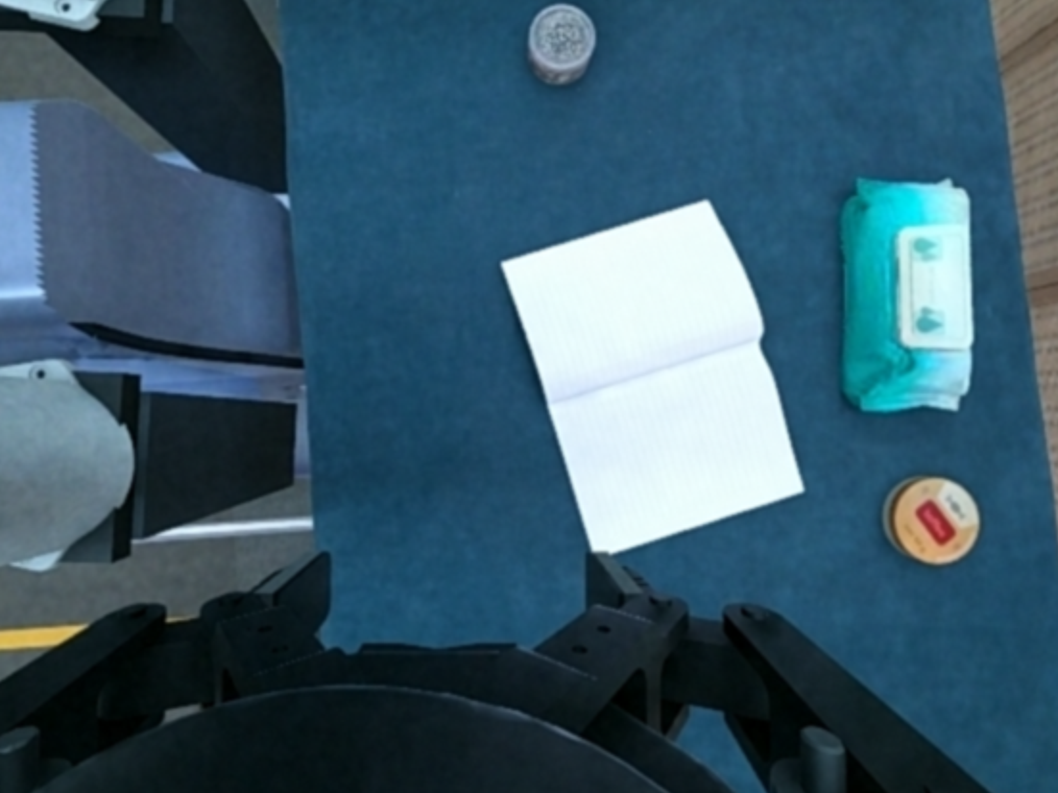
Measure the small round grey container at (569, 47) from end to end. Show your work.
Physical span ≈ 6.5 cm
Opposite edges: (561, 4), (561, 72)
Span in the image = 72 − 4 = 68 px
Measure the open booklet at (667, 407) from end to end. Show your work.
Physical span ≈ 29.5 cm
Opposite edges: (611, 228), (705, 524)
Span in the image = √((705 − 611)² + (524 − 228)²) = 311 px
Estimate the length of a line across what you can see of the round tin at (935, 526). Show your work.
Physical span ≈ 7.9 cm
Opposite edges: (935, 478), (935, 564)
Span in the image = 564 − 478 = 86 px
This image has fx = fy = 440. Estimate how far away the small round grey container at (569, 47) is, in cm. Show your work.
Distance from the camera = focal length × physical span ÷ span in the image = 440 × 6.5 ÷ 68 = 42.1 cm
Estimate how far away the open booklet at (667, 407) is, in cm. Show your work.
Distance from the camera = focal length × physical span ÷ span in the image = 440 × 29.5 ÷ 311 = 41.7 cm
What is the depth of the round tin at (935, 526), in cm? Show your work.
Distance from the camera = focal length × physical span ÷ span in the image = 440 × 7.9 ÷ 86 = 40.4 cm
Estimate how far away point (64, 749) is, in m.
0.071
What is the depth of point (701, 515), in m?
0.415
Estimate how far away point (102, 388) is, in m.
0.395
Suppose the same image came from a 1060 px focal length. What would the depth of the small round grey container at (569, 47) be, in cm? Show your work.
Distance from the camera = focal length × physical span ÷ span in the image = 1060 × 6.5 ÷ 68 = 101.3 cm
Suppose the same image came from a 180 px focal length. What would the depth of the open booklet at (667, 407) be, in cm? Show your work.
Distance from the camera = focal length × physical span ÷ span in the image = 180 × 29.5 ÷ 311 = 17.1 cm
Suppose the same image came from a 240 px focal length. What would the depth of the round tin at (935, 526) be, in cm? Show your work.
Distance from the camera = focal length × physical span ÷ span in the image = 240 × 7.9 ÷ 86 = 22.0 cm
